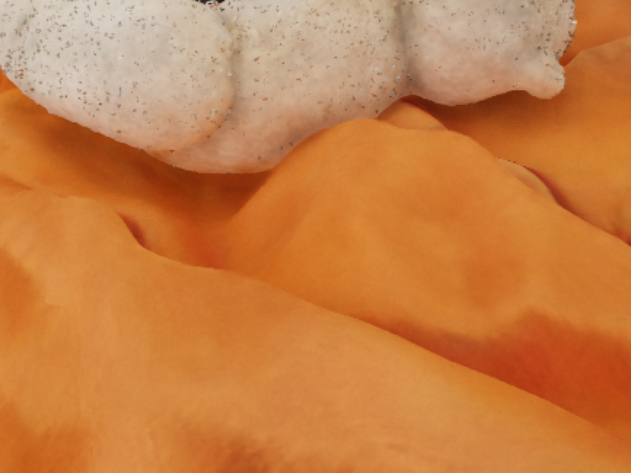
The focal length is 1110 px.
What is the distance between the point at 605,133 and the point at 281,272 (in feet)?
0.418

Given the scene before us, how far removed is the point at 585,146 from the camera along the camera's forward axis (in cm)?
34.4

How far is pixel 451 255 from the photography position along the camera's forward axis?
0.277 m

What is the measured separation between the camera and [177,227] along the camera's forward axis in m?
0.306

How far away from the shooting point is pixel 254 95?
13.04 inches

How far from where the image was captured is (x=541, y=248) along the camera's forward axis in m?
0.269

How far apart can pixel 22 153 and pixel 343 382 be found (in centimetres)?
17.4

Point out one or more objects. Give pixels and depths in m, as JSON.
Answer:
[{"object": "white stuffed toy", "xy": [193, 104], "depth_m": 0.324}]

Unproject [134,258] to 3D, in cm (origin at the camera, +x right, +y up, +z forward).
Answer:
(-4.1, -0.5, 25.0)

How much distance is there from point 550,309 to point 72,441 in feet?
0.366

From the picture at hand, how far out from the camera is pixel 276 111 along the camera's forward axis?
0.335 meters

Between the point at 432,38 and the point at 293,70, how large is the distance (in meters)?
0.047

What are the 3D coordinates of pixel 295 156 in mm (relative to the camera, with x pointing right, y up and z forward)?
(-6, 24, 334)

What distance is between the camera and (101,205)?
26.9 cm

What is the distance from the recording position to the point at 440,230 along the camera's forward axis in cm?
28.4
